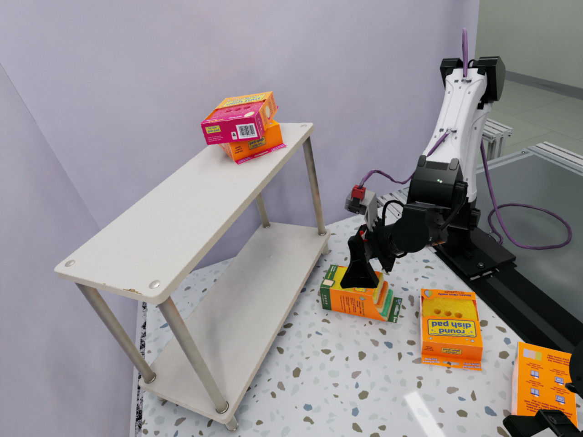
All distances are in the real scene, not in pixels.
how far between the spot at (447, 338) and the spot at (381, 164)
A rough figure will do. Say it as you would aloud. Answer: twenty-two inches
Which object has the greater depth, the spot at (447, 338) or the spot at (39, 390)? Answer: the spot at (447, 338)
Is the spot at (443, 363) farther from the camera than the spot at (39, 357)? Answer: yes
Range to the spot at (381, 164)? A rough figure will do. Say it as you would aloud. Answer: forty-two inches
